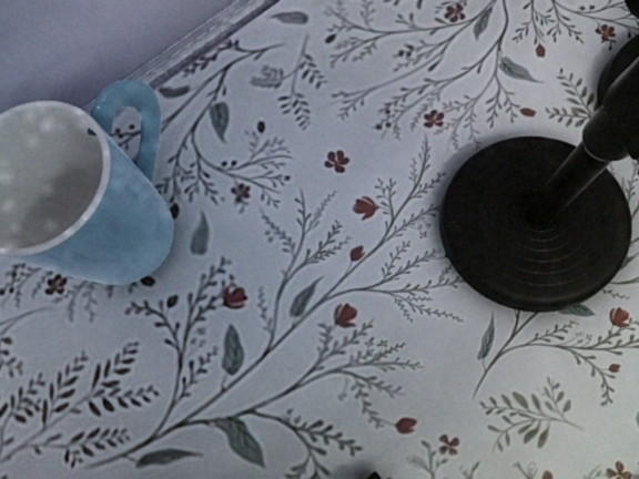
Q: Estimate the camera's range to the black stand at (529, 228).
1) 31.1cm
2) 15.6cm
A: 1
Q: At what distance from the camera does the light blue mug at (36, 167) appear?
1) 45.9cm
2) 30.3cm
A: 2
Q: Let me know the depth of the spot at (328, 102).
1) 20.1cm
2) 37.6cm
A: 2
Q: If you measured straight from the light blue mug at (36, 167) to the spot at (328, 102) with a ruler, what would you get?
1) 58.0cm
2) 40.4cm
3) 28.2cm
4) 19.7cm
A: 4
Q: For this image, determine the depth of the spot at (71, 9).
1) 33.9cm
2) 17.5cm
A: 1
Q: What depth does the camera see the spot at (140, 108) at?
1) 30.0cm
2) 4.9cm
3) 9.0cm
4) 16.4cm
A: 1
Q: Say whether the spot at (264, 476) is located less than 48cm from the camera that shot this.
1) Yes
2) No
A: 1
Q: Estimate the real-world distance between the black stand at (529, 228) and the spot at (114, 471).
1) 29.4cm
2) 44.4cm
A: 1
